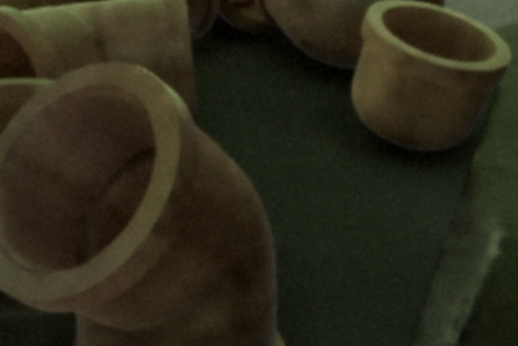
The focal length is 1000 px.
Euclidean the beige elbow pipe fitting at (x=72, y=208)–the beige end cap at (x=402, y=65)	99 mm
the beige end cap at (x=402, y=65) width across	32 mm
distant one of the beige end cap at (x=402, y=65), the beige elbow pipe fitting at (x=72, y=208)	the beige end cap
